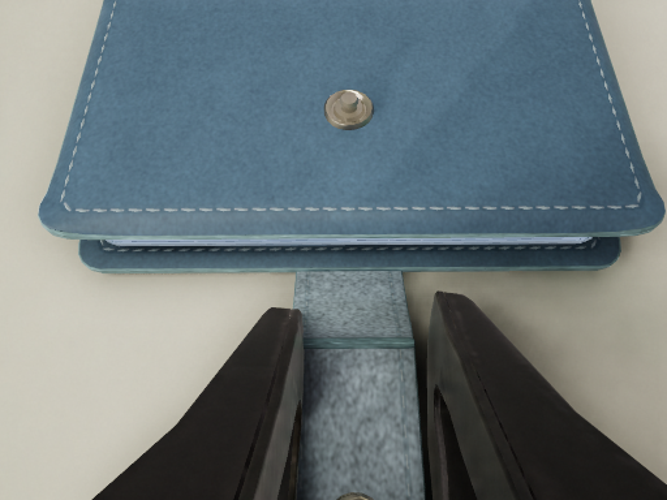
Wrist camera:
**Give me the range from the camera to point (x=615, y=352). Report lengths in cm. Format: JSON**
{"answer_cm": 9.2}

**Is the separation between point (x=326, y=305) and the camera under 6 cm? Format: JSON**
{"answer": false}

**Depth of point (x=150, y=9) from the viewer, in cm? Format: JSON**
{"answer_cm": 10.6}

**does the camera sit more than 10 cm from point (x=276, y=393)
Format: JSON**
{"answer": false}

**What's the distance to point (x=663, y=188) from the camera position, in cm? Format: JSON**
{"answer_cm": 10.8}

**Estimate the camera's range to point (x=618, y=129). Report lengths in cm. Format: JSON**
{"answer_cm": 9.1}

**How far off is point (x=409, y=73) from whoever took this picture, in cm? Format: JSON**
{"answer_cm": 9.8}

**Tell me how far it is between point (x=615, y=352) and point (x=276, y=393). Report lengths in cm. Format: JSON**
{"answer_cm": 6.7}

